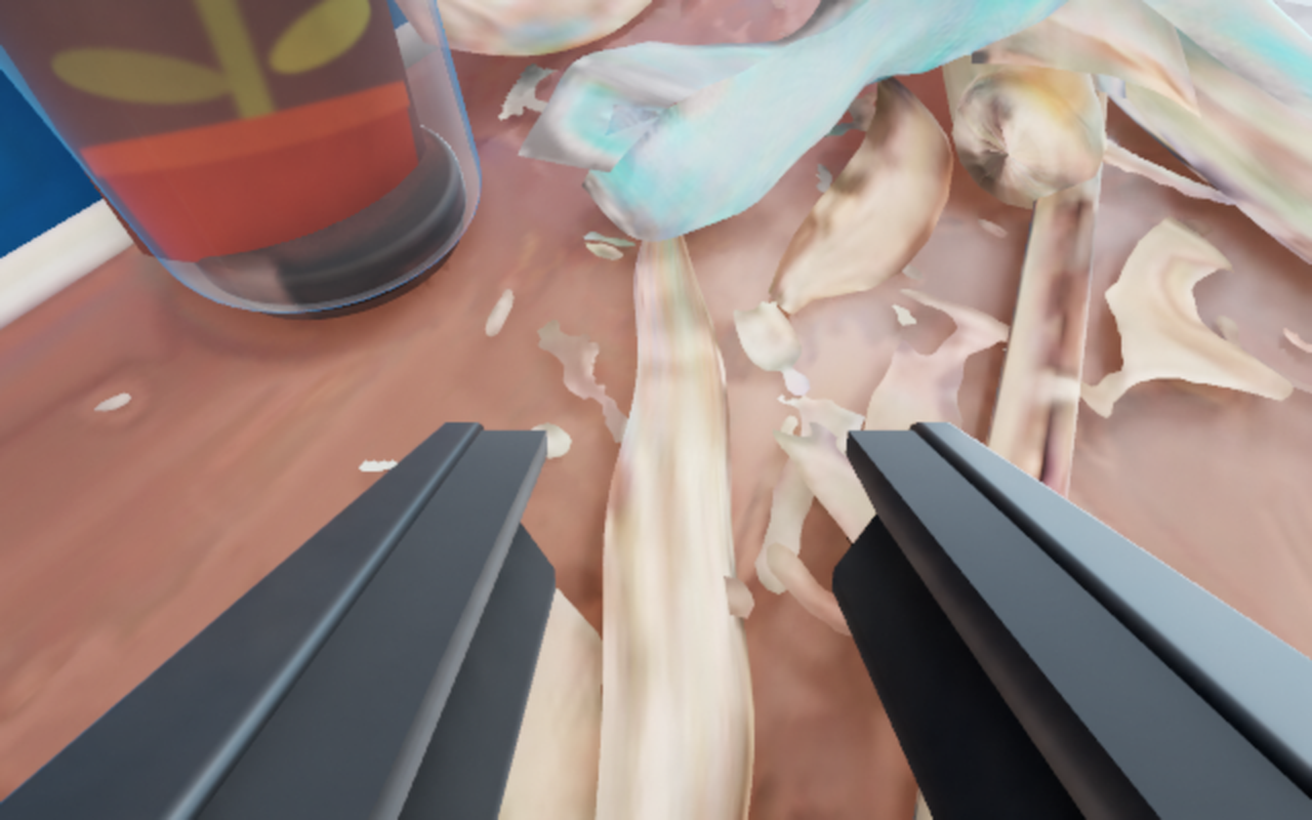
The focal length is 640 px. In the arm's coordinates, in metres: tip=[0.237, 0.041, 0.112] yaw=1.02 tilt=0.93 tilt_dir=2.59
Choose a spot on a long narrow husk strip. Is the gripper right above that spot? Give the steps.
Long narrow husk strip: at (679, 558)
Spot straight below the gripper: (690, 555)
Gap right in the picture ≈ -0.001 m
Gap up in the picture ≈ 0.000 m
Picture right, in the arm's axes = (cos(yaw), sin(yaw)) = (cos(1.02), sin(1.02)) = (0.523, 0.852)
Picture up, in the arm's axes = (-sin(yaw), cos(yaw)) = (-0.852, 0.523)
Move = gap right × picture right + gap up × picture up = -0.001 × (0.523, 0.852) + 0.000 × (-0.852, 0.523) = (-0.001, -0.001) m
Goal = tip + move = (0.237, 0.041) + (-0.001, -0.001) = (0.236, 0.040) m
Length of the move = √((-0.001)² + (-0.001)²) = 0.001 m
Lined up (within 0.02 m)? 0.001 < 0.02, so yes
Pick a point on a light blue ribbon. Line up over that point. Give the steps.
Light blue ribbon: at (628, 132)
Spot straight below the gripper: (690, 555)
Gap right in the picture ≈ -0.009 m
Gap up in the picture ≈ 0.063 m
Picture right, in the arm's axes = (cos(yaw), sin(yaw)) = (cos(1.02), sin(1.02)) = (0.523, 0.852)
Picture up, in the arm's axes = (-sin(yaw), cos(yaw)) = (-0.852, 0.523)
Move = gap right × picture right + gap up × picture up = -0.009 × (0.523, 0.852) + 0.063 × (-0.852, 0.523) = (-0.058, 0.025) m
Goal = tip + move = (0.237, 0.041) + (-0.058, 0.025) = (0.179, 0.066) m
Length of the move = √((-0.058)² + 0.025²) = 0.063 m
Lined up to begin with (within 0.02 m)? 0.063 ≥ 0.02, so no
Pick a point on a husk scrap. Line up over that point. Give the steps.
Husk scrap: at (1167, 283)
Spot straight below the gripper: (690, 555)
Gap right in the picture ≈ 0.095 m
Gap up in the picture ≈ 0.057 m
Picture right, in the arm's axes = (cos(yaw), sin(yaw)) = (cos(1.02), sin(1.02)) = (0.523, 0.852)
Picture up, in the arm's axes = (-sin(yaw), cos(yaw)) = (-0.852, 0.523)
Move = gap right × picture right + gap up × picture up = 0.095 × (0.523, 0.852) + 0.057 × (-0.852, 0.523) = (0.001, 0.111) m
Goal = tip + move = (0.237, 0.041) + (0.001, 0.111) = (0.238, 0.152) m
Length of the move = √(0.001² + 0.111²) = 0.111 m
Lined up to begin with (within 0.02 m)? 0.111 ≥ 0.02, so no
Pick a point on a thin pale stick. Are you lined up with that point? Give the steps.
Thin pale stick: at (1071, 214)
Spot straight below the gripper: (690, 555)
Gap right in the picture ≈ 0.074 m
Gap up in the picture ≈ 0.067 m
Picture right, in the arm's axes = (cos(yaw), sin(yaw)) = (cos(1.02), sin(1.02)) = (0.523, 0.852)
Picture up, in the arm's axes = (-sin(yaw), cos(yaw)) = (-0.852, 0.523)
Move = gap right × picture right + gap up × picture up = 0.074 × (0.523, 0.852) + 0.067 × (-0.852, 0.523) = (-0.018, 0.098) m
Goal = tip + move = (0.237, 0.041) + (-0.018, 0.098) = (0.219, 0.139) m
Length of the move = √((-0.018)² + 0.098²) = 0.100 m
Lined up (within 0.02 m)? 0.100 ≥ 0.02, so no
